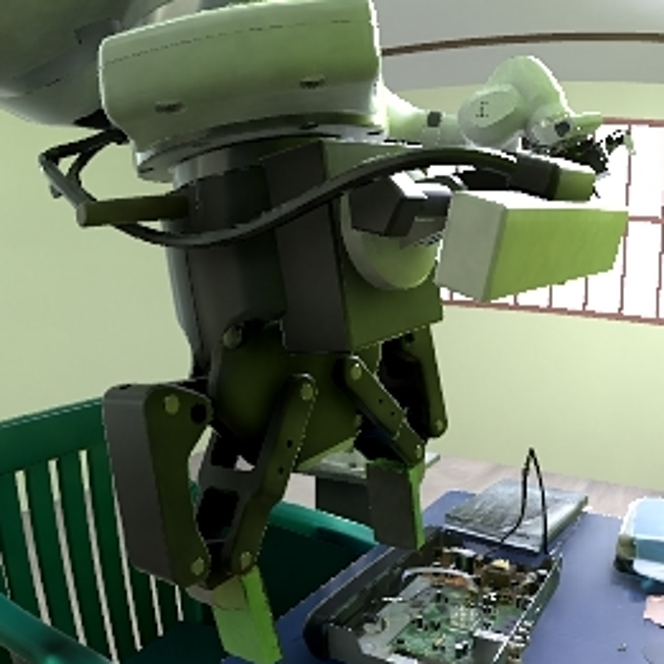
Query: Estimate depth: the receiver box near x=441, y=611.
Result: approximately 0.549 m
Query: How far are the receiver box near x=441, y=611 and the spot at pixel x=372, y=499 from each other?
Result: approximately 0.349 m
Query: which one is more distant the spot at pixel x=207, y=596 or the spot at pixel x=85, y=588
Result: the spot at pixel x=85, y=588
